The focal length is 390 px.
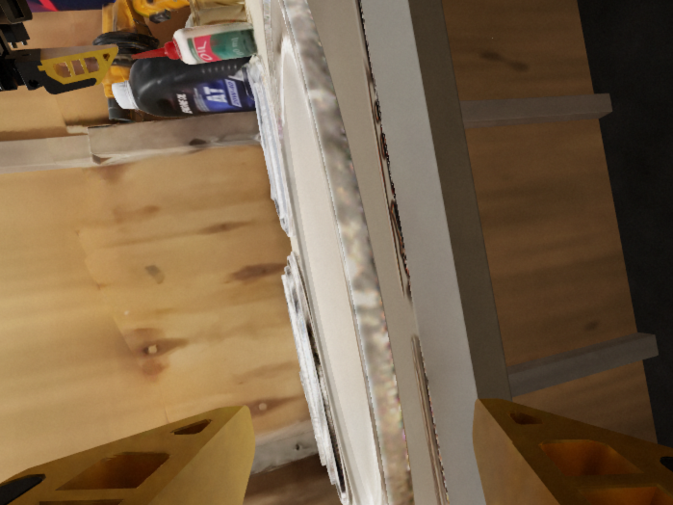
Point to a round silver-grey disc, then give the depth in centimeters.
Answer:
(263, 129), 73.1 centimeters

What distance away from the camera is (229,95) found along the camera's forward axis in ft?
2.287

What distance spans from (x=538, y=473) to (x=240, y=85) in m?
0.715

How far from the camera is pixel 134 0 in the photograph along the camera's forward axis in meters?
0.728

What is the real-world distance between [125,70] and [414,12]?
2.148 ft

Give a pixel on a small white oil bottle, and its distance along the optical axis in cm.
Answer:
(243, 38), 56.7 cm

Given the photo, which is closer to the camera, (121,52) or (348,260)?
(348,260)

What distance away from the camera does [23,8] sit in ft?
1.338

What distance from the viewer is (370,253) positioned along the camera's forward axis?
72 mm

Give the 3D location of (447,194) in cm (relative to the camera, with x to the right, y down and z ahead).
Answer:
(7.5, -3.8, 24.8)

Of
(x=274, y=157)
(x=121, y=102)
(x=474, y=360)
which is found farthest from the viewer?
(x=121, y=102)

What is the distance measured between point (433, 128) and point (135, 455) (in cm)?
23.7

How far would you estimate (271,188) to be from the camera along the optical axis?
75.5cm

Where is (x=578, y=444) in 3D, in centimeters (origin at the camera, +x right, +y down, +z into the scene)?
(4.1, 3.3, 6.0)

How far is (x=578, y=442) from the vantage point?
60 mm

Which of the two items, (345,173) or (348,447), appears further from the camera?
(348,447)

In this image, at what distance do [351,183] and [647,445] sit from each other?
67mm

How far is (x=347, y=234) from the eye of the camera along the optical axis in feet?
0.237

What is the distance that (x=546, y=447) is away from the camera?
61 millimetres
